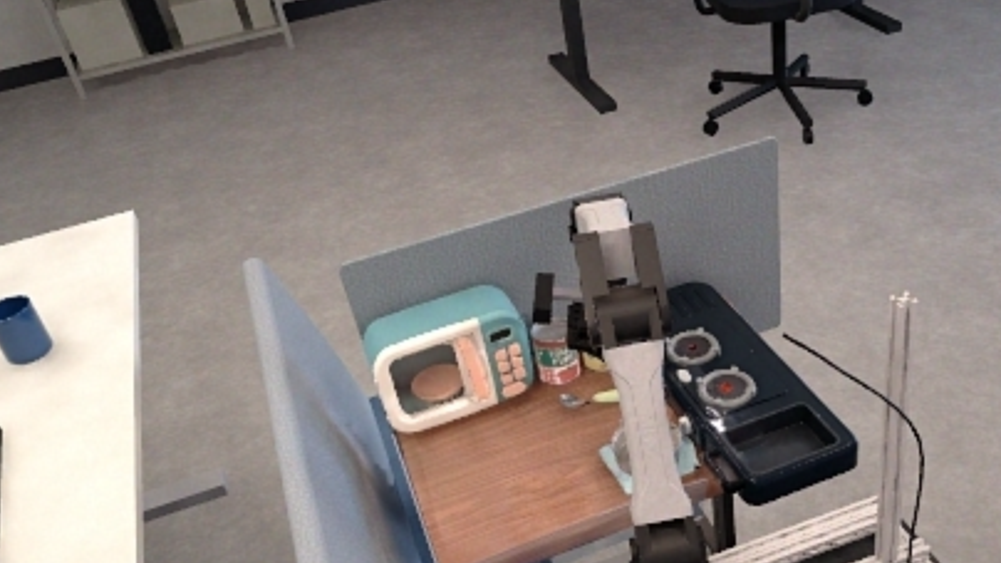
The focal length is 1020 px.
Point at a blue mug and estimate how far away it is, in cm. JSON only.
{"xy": [21, 316], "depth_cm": 171.7}
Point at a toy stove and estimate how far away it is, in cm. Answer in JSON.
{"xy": [779, 447], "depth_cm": 139.3}
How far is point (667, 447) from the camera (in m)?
1.110
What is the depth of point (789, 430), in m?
1.419
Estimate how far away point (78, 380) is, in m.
1.704
